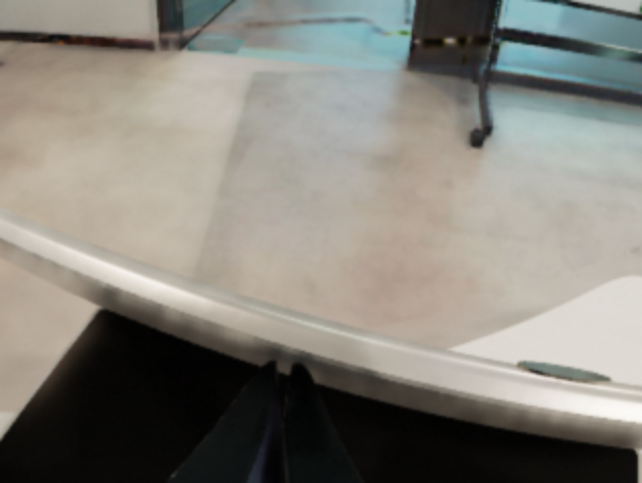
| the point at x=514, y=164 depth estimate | 1.689 m |
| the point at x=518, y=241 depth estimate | 1.423 m |
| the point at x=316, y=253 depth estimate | 1.378 m |
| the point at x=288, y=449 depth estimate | 0.080 m |
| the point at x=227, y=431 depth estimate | 0.083 m |
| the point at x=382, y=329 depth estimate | 1.210 m |
